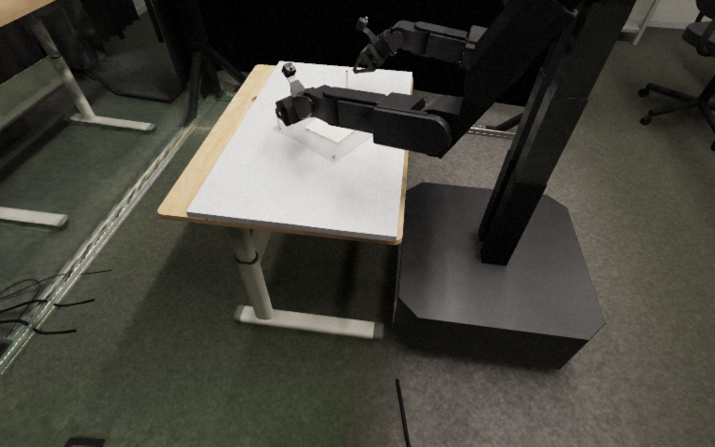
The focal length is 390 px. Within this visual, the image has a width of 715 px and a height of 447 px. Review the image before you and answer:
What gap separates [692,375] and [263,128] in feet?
5.26

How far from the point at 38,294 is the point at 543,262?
1.81 metres

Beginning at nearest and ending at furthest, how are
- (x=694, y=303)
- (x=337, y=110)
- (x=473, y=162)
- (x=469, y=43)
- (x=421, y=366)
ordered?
(x=337, y=110) < (x=469, y=43) < (x=421, y=366) < (x=694, y=303) < (x=473, y=162)

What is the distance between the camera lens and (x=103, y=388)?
1.21 metres

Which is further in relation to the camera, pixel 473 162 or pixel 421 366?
pixel 473 162

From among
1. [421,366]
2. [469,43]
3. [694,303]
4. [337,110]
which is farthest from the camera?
[694,303]

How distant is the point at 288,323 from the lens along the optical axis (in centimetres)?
133.9

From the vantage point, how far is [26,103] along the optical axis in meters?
1.83

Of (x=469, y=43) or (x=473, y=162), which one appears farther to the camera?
(x=473, y=162)

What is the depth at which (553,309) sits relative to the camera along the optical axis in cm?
114.9

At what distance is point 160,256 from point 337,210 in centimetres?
100.1

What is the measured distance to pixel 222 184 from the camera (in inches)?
38.84

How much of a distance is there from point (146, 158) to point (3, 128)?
0.58 metres

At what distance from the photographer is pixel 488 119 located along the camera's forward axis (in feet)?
7.56

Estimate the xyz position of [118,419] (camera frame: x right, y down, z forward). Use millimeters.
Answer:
(-715, 587, 1155)

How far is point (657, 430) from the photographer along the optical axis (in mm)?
1161

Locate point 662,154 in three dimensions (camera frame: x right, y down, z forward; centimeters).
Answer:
(166.3, -37.8, 210.3)

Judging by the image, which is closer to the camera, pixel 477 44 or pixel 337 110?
pixel 477 44

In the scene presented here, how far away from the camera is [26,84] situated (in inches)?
71.66

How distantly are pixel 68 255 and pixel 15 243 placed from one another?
0.26m

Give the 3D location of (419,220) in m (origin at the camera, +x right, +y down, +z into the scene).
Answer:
(0.223, -0.012, 1.388)

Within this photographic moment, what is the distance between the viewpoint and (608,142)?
216.5 cm

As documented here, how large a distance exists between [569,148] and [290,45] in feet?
5.54
